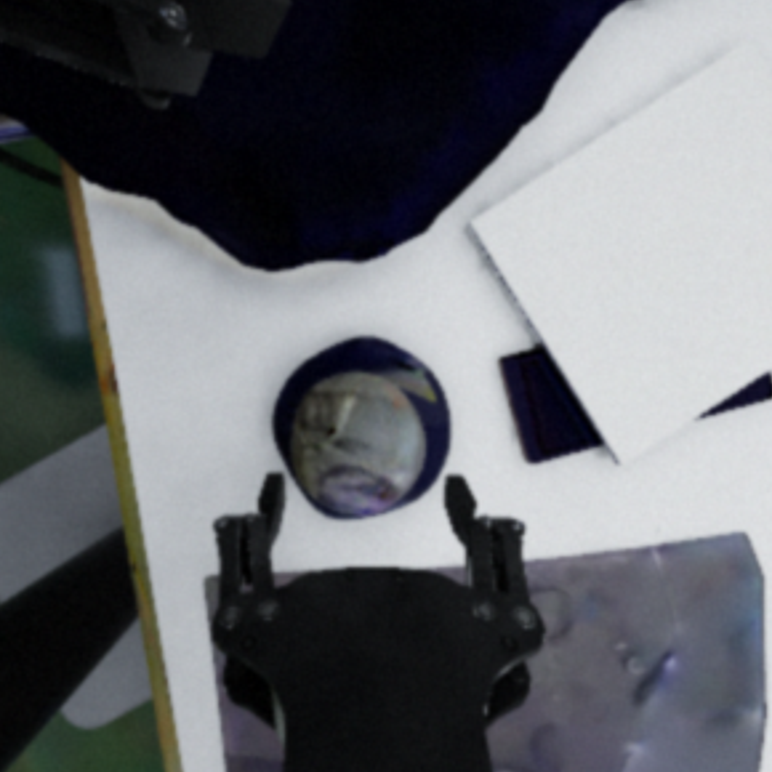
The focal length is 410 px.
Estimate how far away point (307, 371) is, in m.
0.239
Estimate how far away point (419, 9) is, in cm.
19.9
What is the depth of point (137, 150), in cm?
21.5
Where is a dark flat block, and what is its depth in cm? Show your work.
Pixel: (539, 408)
Opposite edges: (534, 348), (564, 455)
Apparent size = sqrt((564 - 534)^2 + (455 - 348)^2) = 111 px
True size ≈ 7.0 cm
Depth = focal length * true size / apparent size = 410 * 7.0 / 111 = 25.9 cm
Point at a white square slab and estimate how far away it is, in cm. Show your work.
Pixel: (722, 214)
Opposite edges: (604, 133), (760, 375)
Apparent size = sqrt((760 - 604)^2 + (375 - 133)^2) = 288 px
True size ≈ 17.7 cm
Depth = focal length * true size / apparent size = 410 * 17.7 / 288 = 25.2 cm
